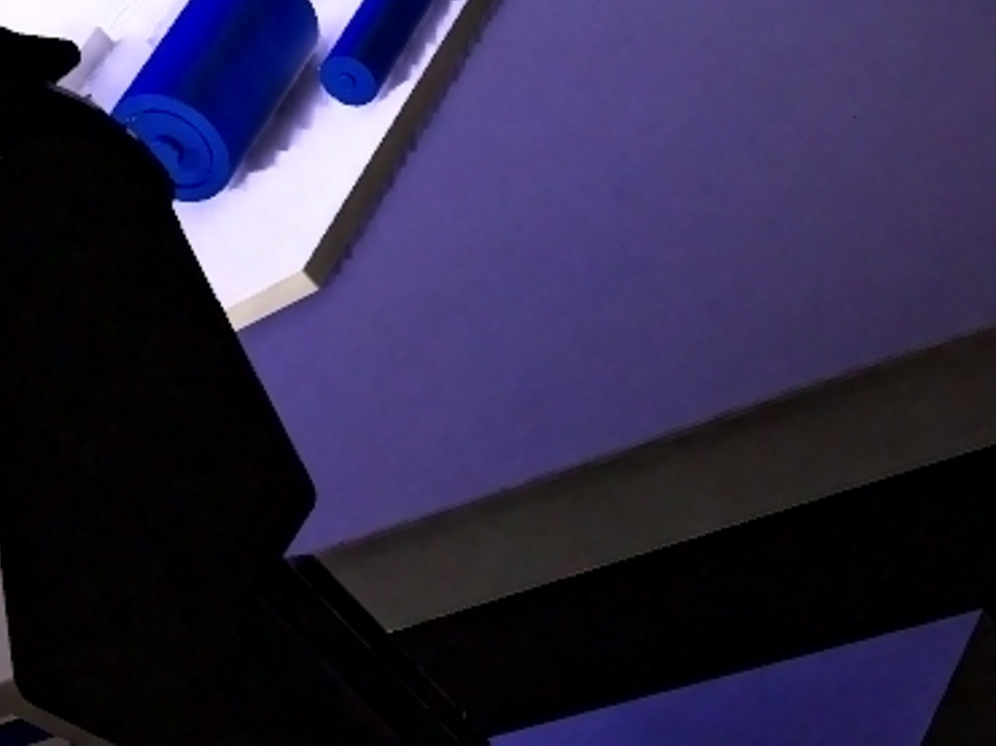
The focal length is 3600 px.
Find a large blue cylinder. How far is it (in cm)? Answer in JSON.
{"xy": [240, 4], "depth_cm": 89.2}
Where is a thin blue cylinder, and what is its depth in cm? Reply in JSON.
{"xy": [364, 44], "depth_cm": 84.4}
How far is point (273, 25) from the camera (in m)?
0.892
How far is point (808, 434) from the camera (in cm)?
59.2
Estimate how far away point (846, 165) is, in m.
0.633
